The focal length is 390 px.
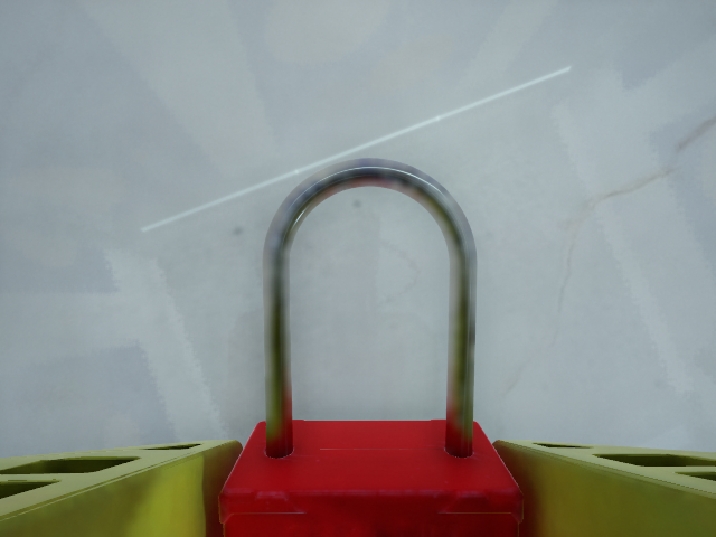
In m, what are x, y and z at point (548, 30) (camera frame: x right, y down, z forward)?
(0.059, -0.074, 0.121)

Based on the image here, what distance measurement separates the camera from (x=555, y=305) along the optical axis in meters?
0.12

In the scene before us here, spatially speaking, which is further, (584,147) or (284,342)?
(584,147)

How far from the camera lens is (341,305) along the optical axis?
11.0 cm

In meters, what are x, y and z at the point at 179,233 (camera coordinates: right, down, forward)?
(-0.049, -0.010, 0.108)

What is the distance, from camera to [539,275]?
0.12 meters

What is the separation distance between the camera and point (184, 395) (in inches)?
4.11

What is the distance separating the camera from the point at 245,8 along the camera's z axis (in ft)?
0.37

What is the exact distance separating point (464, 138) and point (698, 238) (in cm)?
7.9

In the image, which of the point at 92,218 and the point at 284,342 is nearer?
the point at 284,342

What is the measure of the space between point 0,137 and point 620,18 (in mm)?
186

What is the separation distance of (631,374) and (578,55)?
98 millimetres

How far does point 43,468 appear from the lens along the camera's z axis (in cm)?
4.3

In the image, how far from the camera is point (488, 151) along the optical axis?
117 millimetres

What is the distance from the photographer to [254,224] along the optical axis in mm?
109

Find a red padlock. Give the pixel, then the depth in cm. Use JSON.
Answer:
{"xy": [345, 483], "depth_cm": 5.0}

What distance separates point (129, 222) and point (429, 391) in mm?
95

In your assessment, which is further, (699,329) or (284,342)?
(699,329)
